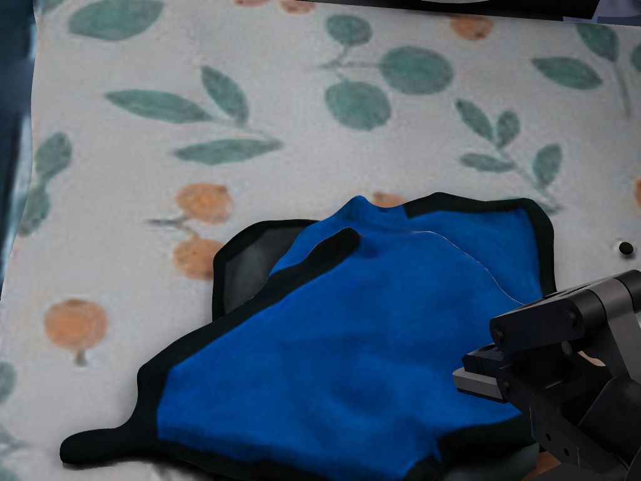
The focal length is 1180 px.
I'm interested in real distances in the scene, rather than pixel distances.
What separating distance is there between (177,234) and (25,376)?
0.296 feet

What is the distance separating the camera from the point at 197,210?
522mm

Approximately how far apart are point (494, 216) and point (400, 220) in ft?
0.138

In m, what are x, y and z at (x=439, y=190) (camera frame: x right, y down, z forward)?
(0.055, -0.023, 0.542)

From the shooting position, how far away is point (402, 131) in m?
0.558

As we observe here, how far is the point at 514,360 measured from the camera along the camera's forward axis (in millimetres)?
385

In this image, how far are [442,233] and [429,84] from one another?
10.3 cm

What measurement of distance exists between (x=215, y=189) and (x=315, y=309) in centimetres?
9.0

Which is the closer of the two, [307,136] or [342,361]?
[342,361]

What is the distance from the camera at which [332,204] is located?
531mm

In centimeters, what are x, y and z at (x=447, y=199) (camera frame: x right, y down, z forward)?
(5.5, -1.8, 51.7)

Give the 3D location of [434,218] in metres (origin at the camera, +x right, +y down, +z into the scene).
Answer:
(0.049, -0.010, 0.509)

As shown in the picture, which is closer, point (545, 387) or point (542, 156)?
point (545, 387)

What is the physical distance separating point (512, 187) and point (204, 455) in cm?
19.6

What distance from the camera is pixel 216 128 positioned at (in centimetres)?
54.8

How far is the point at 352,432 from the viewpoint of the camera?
1.474 feet

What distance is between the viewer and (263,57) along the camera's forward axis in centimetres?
57.4

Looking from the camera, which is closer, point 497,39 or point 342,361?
point 342,361

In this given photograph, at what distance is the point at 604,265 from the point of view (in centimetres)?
52.9

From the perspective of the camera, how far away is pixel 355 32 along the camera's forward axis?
1.933 ft

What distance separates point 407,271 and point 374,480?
86mm

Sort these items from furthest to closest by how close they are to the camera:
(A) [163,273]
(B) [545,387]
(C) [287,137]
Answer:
(C) [287,137] → (A) [163,273] → (B) [545,387]

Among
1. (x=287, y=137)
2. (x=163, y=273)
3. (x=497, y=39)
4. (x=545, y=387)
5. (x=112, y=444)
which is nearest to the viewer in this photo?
(x=545, y=387)
